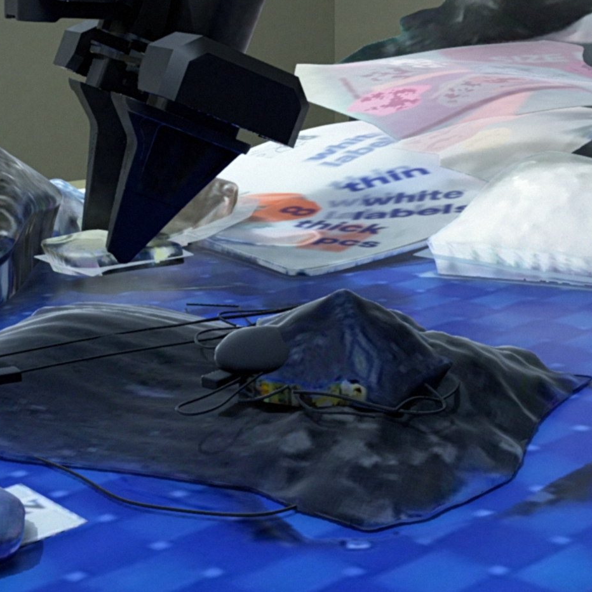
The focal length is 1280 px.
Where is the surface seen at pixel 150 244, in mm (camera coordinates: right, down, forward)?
(-65, -23, 575)

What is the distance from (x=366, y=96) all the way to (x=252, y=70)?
382 millimetres

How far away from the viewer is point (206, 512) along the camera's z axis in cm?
32.4

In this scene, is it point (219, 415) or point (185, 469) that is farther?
point (219, 415)

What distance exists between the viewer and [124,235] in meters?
0.561

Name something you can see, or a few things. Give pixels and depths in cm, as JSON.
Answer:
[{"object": "pink printed film", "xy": [512, 72], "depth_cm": 88.2}]

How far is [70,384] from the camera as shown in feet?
1.325

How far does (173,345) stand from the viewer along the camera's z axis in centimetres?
42.5

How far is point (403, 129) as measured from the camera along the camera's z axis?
802mm

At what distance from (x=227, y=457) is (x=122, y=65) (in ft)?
0.971

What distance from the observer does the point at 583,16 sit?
3.302 ft

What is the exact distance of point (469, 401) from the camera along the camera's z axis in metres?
0.380

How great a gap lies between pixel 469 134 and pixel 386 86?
0.148m

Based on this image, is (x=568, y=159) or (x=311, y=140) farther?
(x=311, y=140)

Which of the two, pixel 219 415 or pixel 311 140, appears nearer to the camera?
pixel 219 415

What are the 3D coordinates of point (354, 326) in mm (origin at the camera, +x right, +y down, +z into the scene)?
(17, 9, 377)

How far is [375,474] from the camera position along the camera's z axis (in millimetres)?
335

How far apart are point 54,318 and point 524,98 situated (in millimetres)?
411
